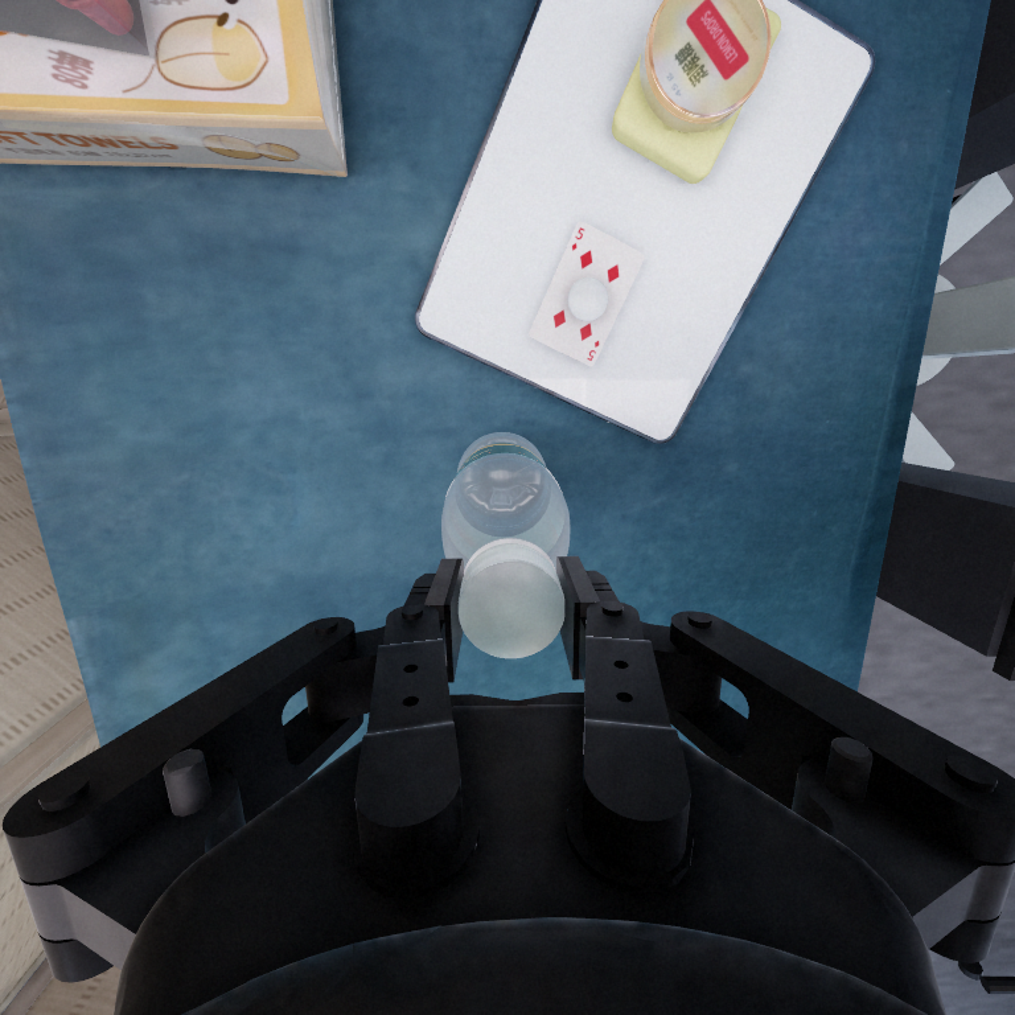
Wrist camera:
Q1. How wide is the playing card, so I know how far to open the claw (millimetres)? Number only.
A1. 55

Q2. How wide is the white puck, so I know how far to open the claw (millimetres)? Number only.
A2. 28

